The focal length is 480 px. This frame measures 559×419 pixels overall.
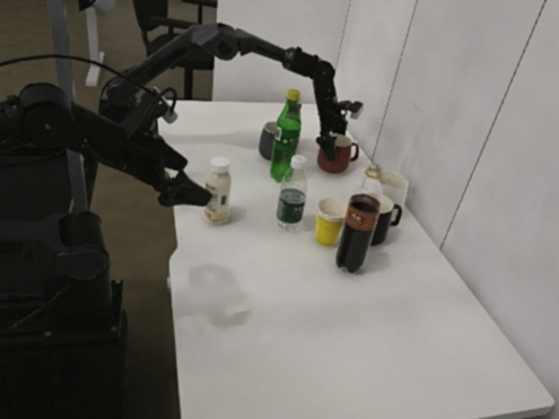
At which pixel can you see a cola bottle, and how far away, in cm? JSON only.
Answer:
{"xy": [366, 209], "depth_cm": 89.2}

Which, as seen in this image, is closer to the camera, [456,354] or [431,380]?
[431,380]

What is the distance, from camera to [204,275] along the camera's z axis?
93.5 cm

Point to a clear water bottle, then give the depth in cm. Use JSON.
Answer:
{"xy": [288, 201], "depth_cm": 102.6}

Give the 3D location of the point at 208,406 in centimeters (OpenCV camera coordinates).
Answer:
(-10.5, 28.9, 71.5)

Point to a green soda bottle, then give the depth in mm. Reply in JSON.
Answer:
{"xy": [290, 116], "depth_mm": 1137}

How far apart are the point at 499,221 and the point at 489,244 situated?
0.177 ft

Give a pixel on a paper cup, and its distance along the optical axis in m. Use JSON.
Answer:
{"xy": [330, 210], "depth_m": 1.065}

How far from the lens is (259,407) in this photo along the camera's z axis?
0.724m

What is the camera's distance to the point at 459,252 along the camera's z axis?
102.9 cm

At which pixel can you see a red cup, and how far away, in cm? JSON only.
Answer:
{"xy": [342, 162], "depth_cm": 128.7}

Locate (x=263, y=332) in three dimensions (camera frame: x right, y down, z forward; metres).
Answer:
(-0.027, 0.213, 0.839)

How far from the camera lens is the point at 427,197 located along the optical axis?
3.733 ft

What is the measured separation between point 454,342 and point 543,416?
0.589ft

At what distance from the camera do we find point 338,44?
159.9cm

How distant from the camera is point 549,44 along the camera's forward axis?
782mm

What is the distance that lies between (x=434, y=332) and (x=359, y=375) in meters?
0.188

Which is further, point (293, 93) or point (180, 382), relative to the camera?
point (293, 93)

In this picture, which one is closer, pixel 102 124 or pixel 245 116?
pixel 102 124

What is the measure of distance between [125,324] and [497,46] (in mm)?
1268

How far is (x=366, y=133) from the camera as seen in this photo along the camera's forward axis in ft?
4.712

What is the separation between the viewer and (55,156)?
119.3 cm
